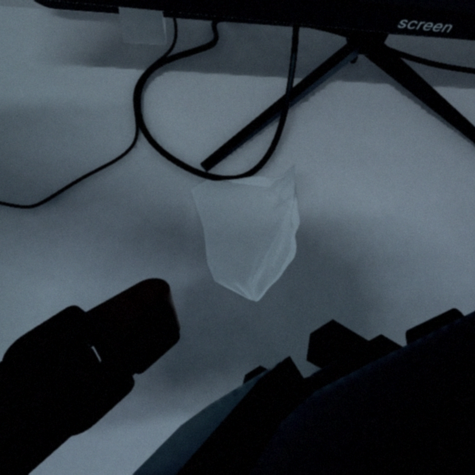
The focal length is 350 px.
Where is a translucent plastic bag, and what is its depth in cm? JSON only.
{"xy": [265, 247], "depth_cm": 24.5}
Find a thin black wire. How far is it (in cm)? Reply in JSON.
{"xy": [57, 193], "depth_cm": 27.5}
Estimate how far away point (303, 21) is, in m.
0.247
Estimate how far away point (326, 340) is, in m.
0.048
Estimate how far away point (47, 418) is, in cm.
10.7
